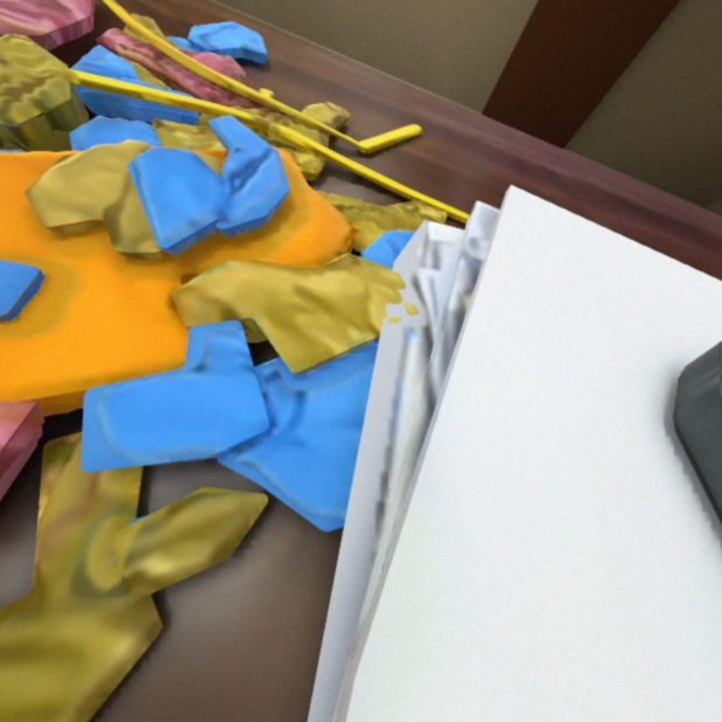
Let me know the depth of the straight yellow balloon near column 396, row 187. In m, please. Digits only.
0.161
What's the z-distance of pixel column 521, row 287 from the camera, in m? Digits only.
0.084
Where along the depth axis is pixel column 399, row 370, counting from the camera, in m? Digits only.
0.086
